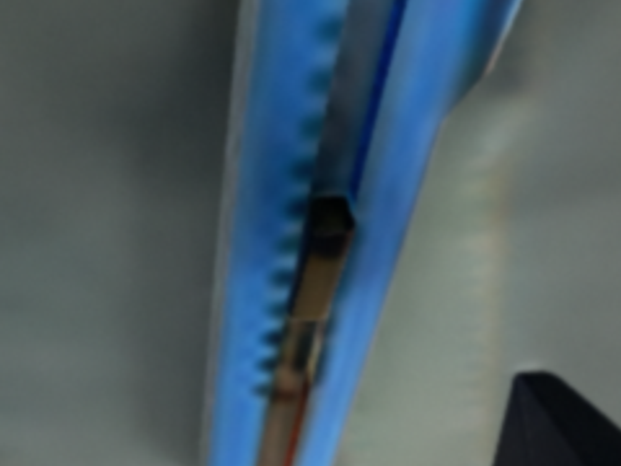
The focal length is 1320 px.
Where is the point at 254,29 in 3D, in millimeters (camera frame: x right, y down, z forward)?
(-4, -13, 87)

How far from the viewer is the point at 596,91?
4.36 inches

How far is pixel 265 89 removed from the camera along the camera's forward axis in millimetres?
91

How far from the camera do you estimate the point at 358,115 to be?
9.7 centimetres

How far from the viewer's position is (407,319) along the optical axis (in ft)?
0.459

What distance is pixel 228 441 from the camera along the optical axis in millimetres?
138

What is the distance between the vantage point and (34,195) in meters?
0.115

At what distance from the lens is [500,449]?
4.42 inches

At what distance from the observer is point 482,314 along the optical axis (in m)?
0.140

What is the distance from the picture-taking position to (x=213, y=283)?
0.131 metres

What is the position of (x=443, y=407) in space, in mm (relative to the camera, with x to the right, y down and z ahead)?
(15, 20, 158)
